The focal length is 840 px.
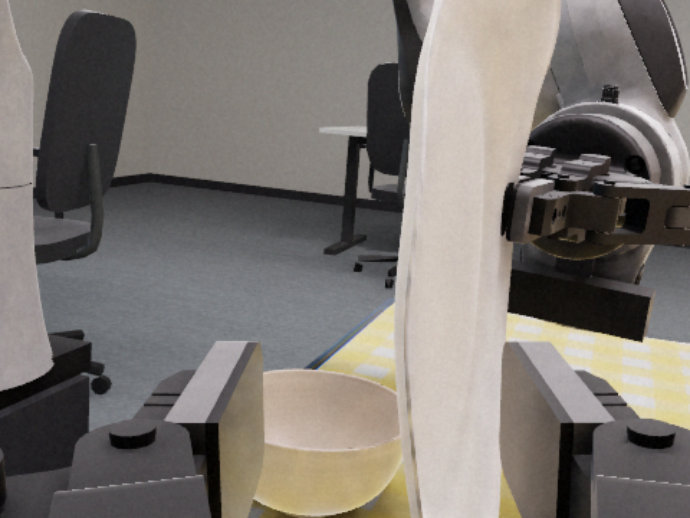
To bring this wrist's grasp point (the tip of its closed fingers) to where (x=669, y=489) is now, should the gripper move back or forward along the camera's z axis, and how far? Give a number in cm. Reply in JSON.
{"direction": "back", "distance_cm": 6.3}

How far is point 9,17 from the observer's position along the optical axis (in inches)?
21.83

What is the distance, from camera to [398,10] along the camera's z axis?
564 mm

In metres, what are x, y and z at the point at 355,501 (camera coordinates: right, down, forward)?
(0.006, 0.131, 0.454)

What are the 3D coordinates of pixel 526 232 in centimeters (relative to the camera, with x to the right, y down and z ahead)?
(6.8, -1.0, 31.3)

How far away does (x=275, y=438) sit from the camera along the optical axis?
530 millimetres

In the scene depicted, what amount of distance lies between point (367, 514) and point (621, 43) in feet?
1.041

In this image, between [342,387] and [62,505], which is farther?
[342,387]

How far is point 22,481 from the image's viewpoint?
0.093 metres

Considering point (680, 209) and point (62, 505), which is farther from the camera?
point (680, 209)

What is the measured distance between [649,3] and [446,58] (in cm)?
35.3

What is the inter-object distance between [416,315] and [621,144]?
264 mm

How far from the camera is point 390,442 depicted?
1.465 ft

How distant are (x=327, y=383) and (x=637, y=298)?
0.204 metres

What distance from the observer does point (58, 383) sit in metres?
0.658

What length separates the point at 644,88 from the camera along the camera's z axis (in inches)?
19.84

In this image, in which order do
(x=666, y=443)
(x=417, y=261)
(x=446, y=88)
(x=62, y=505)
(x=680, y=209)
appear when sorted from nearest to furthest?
(x=62, y=505) → (x=666, y=443) → (x=417, y=261) → (x=446, y=88) → (x=680, y=209)

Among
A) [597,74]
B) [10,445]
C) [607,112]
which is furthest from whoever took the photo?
[10,445]

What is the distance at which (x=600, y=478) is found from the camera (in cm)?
7.0

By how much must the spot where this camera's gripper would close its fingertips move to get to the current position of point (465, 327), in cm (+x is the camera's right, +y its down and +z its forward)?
(3.1, -0.3, 12.5)

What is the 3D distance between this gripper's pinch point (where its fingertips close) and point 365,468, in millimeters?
323

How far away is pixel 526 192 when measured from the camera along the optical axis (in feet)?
1.009

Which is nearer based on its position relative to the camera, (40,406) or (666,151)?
(666,151)

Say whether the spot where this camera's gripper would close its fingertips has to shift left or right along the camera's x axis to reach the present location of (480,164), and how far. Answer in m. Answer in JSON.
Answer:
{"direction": "right", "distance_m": 0.037}

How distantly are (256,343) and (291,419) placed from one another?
41.8cm

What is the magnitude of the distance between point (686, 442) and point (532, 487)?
2.8 cm

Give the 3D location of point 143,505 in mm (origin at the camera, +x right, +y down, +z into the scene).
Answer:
(-16, 19, 66)
